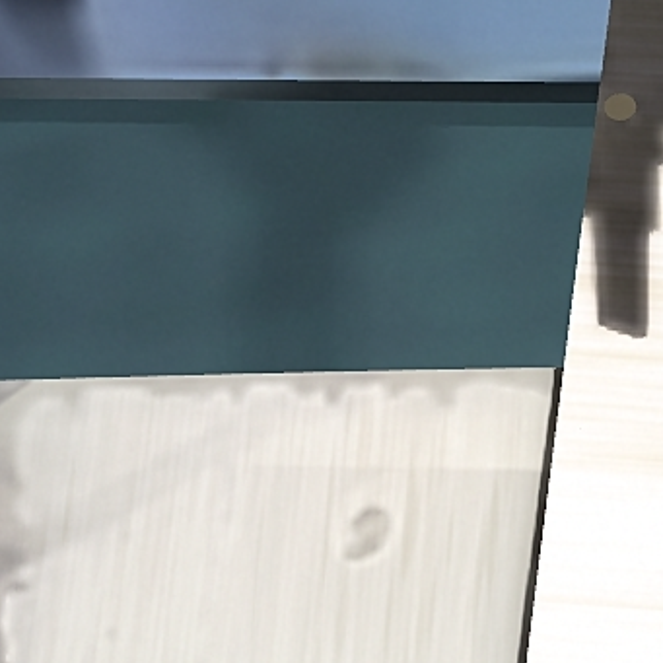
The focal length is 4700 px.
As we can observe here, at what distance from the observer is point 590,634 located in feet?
4.376

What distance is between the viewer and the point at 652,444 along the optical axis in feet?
4.475

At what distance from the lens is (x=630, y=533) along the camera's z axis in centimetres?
134.9

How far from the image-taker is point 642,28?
144.0 cm

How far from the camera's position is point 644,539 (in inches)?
53.07

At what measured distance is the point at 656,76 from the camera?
1.430 m

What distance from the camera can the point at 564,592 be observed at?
1.342 meters

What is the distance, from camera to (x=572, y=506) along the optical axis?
1356mm

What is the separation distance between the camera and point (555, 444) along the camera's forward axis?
136.7 centimetres
